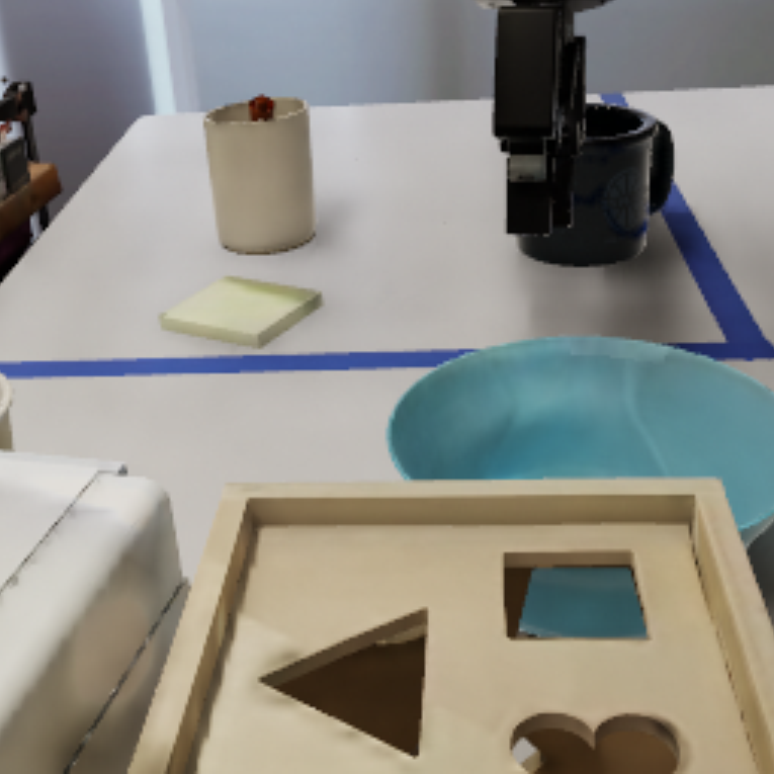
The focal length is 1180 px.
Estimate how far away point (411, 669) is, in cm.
35.4
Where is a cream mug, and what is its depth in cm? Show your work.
Position in the image: (253, 183)
Opposite edges: (209, 181), (312, 173)
Size in the image = √((312 - 209)² + (181 - 173)²) = 103 px
Actual size ≈ 7.6 cm
Depth = focal length × actual size / size in the image = 1180 × 7.6 / 103 = 87.1 cm
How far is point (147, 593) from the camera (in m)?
0.34
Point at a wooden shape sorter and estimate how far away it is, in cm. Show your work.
Position in the image: (344, 578)
Opposite edges: (218, 649), (718, 649)
Size in the image = 718 - 218 = 500 px
Actual size ≈ 12.0 cm
Depth = focal length × actual size / size in the image = 1180 × 12.0 / 500 = 28.3 cm
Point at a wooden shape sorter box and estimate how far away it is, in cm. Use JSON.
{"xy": [745, 611], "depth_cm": 27.5}
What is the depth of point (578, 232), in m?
0.82
